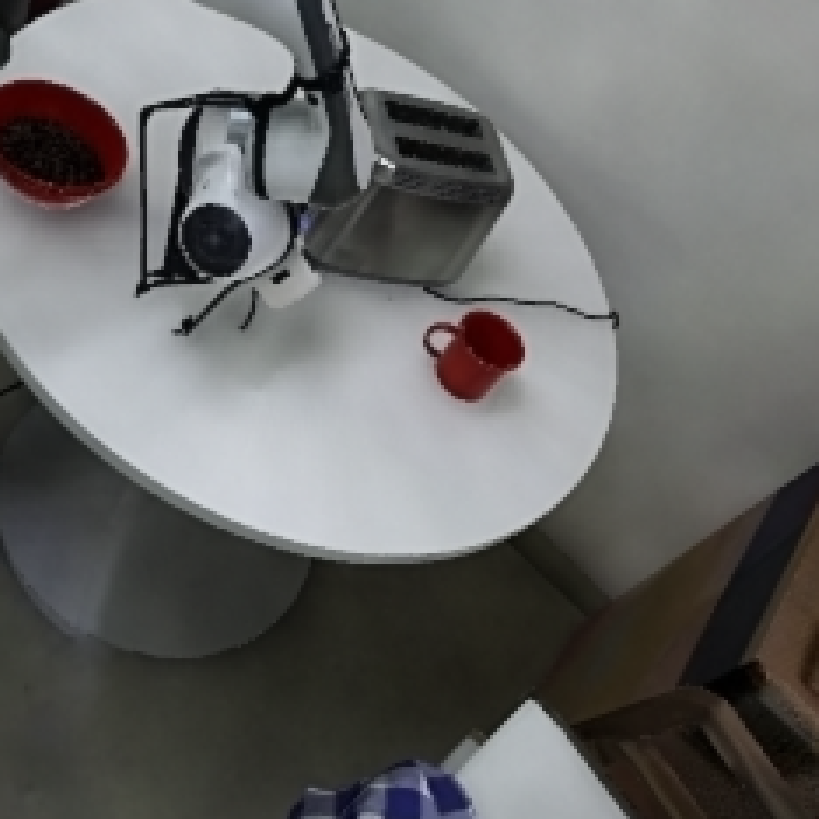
check: width of the red mug < 27 centimeters?
(1) Yes
(2) No
1
What's the camera's distance to the red mug?
(1) 145 centimeters
(2) 232 centimeters
(3) 90 centimeters
(4) 372 centimeters
1
